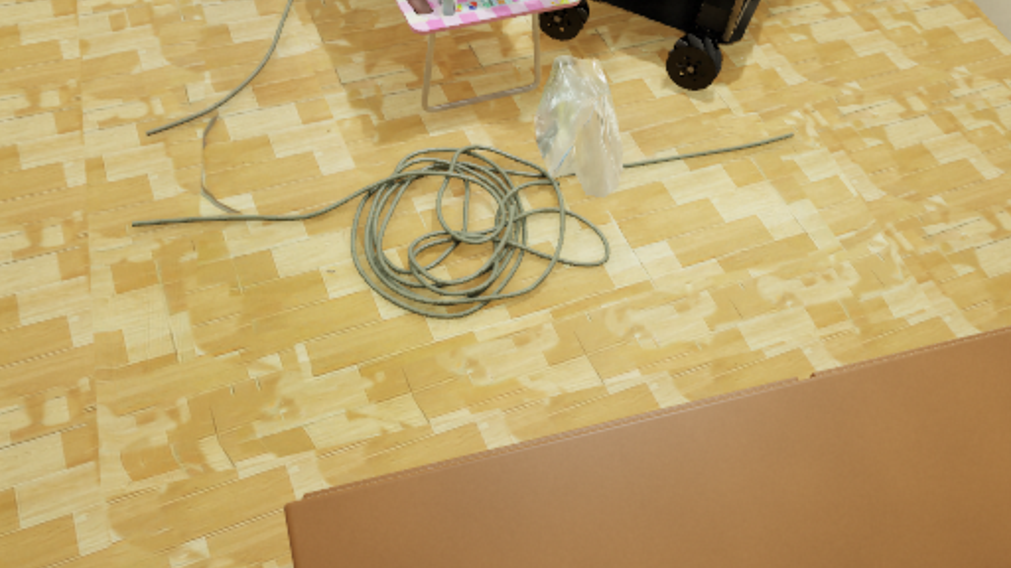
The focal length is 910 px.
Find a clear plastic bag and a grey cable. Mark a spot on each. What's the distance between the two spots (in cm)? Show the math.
Clear plastic bag: at (572, 133), depth ~ 224.7 cm
Grey cable: at (410, 257), depth ~ 207.7 cm
Gap across the image ~ 49.1 cm
Depth gap = 224.7 - 207.7 = 17.0 cm
Distance = sqrt(gap across the image**2 + depth gap**2) = sqrt(49.1**2 + 17.0**2) = 52.0 cm
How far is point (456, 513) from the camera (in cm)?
95.7
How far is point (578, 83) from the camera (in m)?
2.28
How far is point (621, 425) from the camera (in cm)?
104.1
